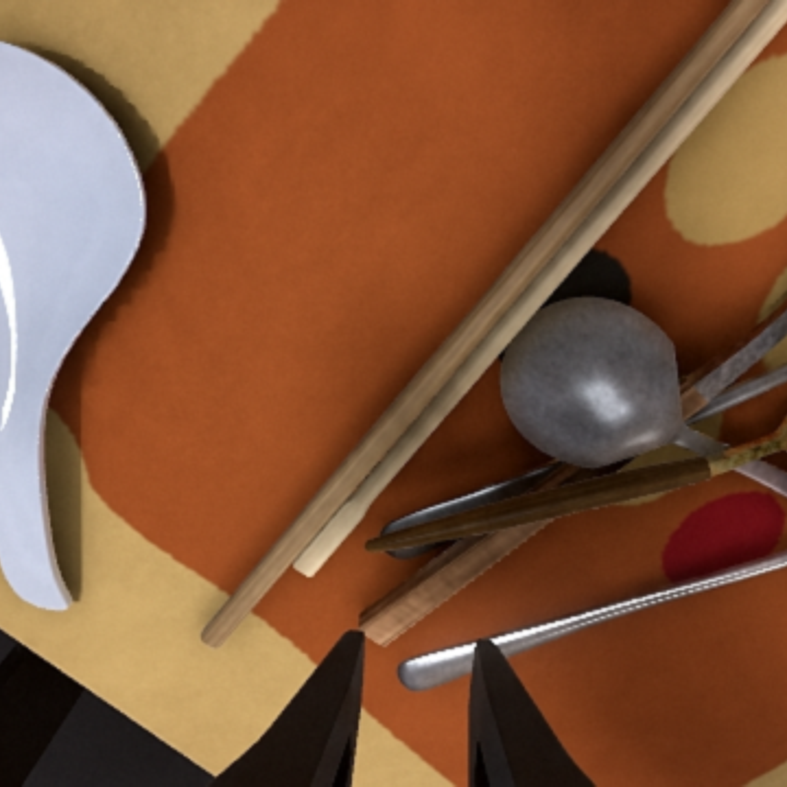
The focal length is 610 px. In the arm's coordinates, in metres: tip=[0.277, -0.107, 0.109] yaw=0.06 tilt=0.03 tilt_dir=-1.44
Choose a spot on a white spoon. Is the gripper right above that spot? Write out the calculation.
White spoon: at (7, 165)
Spot straight below the gripper: (428, 464)
Gap right in the image ≈ -0.098 m
Gap up in the image ≈ 0.069 m
Image right, in the arm's axes = (cos(yaw), sin(yaw)) = (cos(0.06), sin(0.06)) = (0.998, 0.060)
Image up, in the arm's axes = (-sin(yaw), cos(yaw)) = (-0.060, 0.998)
Move = gap right × image right + gap up × image up = -0.098 × (0.998, 0.060) + 0.069 × (-0.060, 0.998) = (-0.102, 0.063) m
Target = tip + move = (0.277, -0.107) + (-0.102, 0.063) = (0.175, -0.044) m
Length of the move = √((-0.102)² + 0.063²) = 0.120 m
Lined up (within 0.02 m)? 0.120 ≥ 0.02, so no
